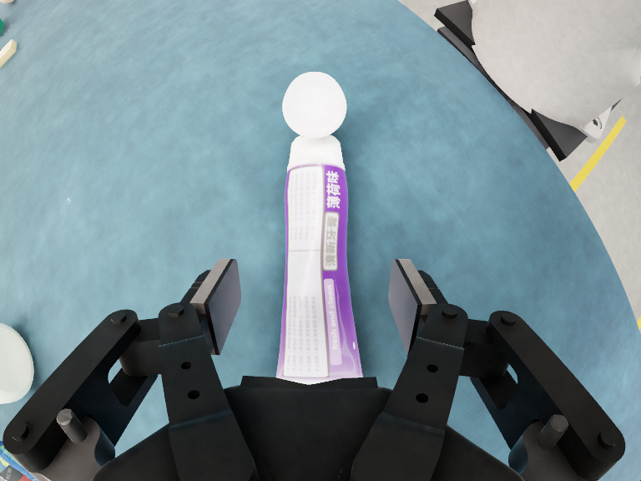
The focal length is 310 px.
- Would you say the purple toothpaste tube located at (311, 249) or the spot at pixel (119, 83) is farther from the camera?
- The spot at pixel (119, 83).
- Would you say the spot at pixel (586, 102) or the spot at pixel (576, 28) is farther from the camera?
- The spot at pixel (586, 102).
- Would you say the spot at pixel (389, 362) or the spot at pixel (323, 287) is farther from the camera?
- The spot at pixel (389, 362).
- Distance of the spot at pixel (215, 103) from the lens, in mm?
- 205mm.
